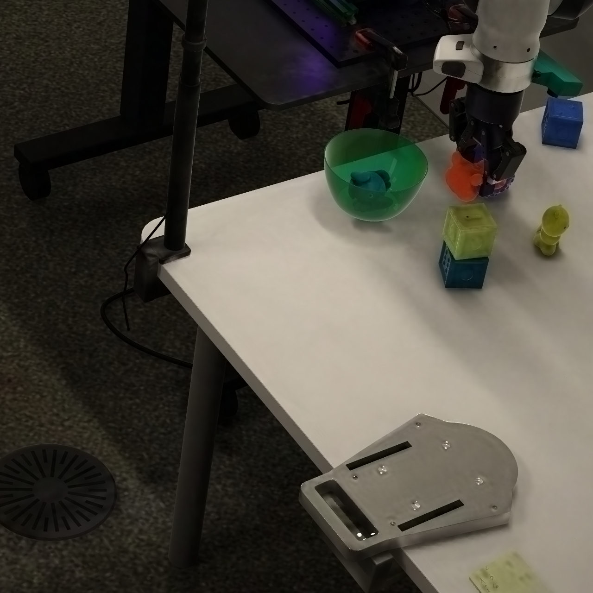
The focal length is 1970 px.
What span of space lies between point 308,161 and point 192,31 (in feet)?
4.992

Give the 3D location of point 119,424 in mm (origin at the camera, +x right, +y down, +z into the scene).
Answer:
(-302, 218, 3359)

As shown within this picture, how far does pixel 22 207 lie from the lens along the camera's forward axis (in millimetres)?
3768

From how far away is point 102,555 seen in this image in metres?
3.131

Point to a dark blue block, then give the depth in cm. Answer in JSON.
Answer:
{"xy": [476, 269], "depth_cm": 273.3}

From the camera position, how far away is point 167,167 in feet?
12.867

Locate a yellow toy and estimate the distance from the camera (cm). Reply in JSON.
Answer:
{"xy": [543, 236], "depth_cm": 281.7}

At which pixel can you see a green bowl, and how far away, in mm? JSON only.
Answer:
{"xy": [412, 169], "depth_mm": 2863}

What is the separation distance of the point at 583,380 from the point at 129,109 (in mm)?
1450

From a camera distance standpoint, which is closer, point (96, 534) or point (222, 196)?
point (96, 534)

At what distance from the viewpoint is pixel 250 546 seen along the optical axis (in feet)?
10.455

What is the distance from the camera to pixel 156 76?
3.751 metres

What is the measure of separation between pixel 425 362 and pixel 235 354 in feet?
0.834

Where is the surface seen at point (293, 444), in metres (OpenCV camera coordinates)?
(-0.005, 0.254, 3.376)

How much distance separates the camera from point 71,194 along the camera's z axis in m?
3.816

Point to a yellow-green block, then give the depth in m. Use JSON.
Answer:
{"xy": [476, 230], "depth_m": 2.685}

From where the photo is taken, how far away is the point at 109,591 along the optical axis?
10.097ft

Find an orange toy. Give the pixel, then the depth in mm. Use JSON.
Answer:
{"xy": [460, 184], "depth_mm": 2658}

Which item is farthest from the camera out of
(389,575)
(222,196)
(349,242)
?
(222,196)

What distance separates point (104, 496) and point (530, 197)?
0.866m

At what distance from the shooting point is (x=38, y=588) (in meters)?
3.063

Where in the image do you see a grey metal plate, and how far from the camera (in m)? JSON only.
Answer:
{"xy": [400, 489], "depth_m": 2.410}

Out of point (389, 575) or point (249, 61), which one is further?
point (249, 61)
